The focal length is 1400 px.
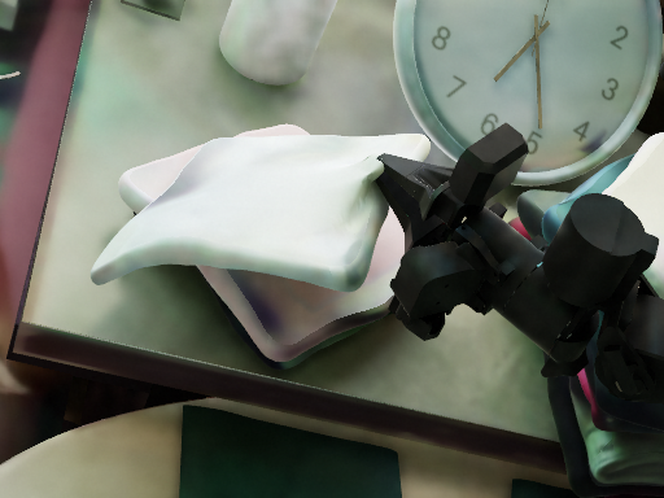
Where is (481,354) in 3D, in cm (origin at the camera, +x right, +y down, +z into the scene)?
(14.1, 9.9, 131.4)

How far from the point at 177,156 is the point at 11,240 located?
0.203 metres

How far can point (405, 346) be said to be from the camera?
128.9 cm

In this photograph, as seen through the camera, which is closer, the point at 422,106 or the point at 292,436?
the point at 292,436

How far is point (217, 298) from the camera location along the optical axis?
4.017 ft

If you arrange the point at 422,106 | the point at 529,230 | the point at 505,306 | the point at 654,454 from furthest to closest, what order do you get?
the point at 422,106 > the point at 529,230 > the point at 654,454 > the point at 505,306

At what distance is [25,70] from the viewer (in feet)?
4.880

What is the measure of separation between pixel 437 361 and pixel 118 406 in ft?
1.381

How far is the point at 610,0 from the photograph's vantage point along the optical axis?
4.871 ft

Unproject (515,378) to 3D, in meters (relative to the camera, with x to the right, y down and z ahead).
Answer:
(0.172, 0.121, 1.309)

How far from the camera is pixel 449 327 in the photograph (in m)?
1.322

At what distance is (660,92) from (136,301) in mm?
675

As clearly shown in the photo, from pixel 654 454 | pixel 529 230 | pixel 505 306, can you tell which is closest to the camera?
pixel 505 306

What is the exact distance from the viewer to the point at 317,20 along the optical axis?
139.6cm

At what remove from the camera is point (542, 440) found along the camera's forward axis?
1275 millimetres

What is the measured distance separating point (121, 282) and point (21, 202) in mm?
204

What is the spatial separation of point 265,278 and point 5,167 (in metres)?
0.356

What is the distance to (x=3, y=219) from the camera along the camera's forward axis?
53.39 inches

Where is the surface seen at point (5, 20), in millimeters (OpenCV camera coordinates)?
(-356, -250, 1526)

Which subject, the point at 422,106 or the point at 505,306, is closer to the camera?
the point at 505,306

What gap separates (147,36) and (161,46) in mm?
18

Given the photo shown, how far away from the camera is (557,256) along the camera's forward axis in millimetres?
992

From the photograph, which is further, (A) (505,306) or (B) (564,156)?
(B) (564,156)
